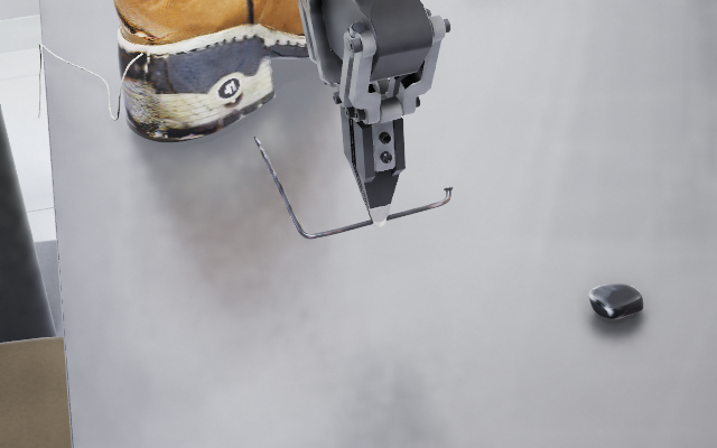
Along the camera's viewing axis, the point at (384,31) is 49.3cm out.
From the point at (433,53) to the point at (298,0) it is 8.0cm.
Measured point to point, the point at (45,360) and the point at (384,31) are 67.6cm apart.
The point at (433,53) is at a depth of 51.6cm.
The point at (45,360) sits 107.4cm from the camera.
